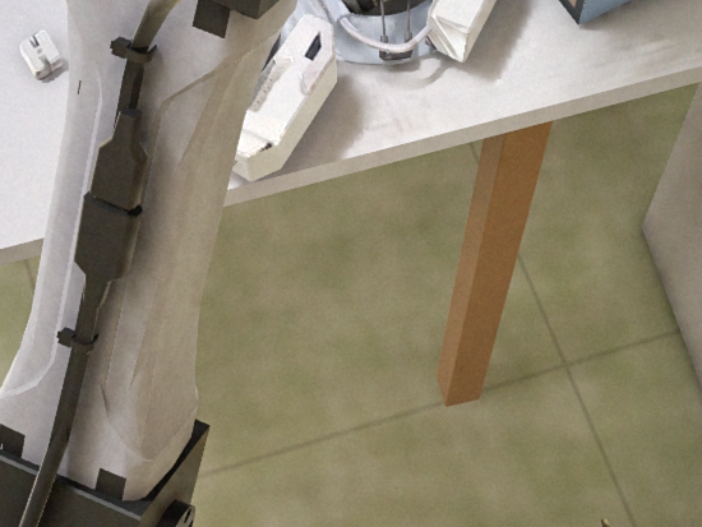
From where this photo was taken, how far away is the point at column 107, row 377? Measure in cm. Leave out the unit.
59
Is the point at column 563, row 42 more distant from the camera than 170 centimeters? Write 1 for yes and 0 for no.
0
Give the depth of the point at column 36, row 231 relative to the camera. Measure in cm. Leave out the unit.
85
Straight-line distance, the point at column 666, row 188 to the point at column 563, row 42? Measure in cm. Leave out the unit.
54
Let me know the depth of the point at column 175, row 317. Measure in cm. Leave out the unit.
59
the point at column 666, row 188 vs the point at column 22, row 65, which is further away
point at column 666, row 188
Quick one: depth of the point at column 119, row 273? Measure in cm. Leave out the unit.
55
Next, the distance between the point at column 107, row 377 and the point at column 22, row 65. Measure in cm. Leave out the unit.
35
